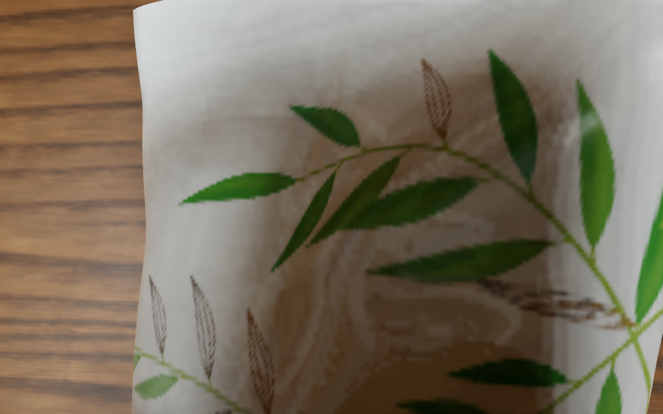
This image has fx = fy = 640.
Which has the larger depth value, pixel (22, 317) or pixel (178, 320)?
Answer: Pixel (22, 317)
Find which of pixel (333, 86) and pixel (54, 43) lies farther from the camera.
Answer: Pixel (54, 43)
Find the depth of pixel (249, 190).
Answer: 7.4 cm
